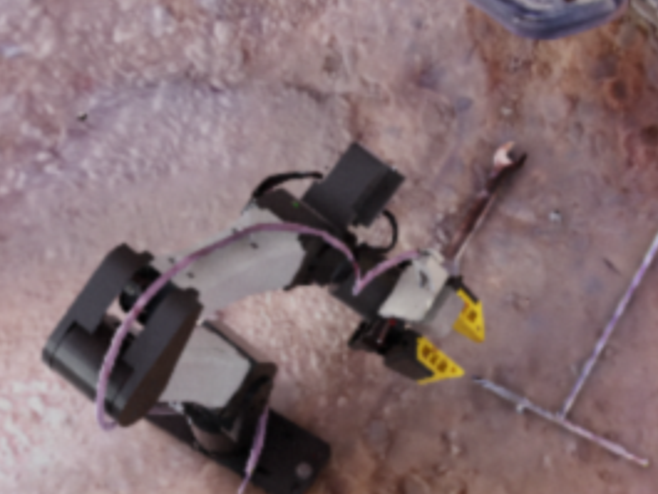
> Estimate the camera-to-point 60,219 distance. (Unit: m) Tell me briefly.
The camera is 3.63 m from point 60,219.
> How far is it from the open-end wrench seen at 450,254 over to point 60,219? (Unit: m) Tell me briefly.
It's about 0.37 m.
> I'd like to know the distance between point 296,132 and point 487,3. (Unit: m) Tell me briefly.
About 0.30 m, straight-line.
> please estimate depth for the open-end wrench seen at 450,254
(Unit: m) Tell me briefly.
Roughly 3.59 m from the viewpoint.
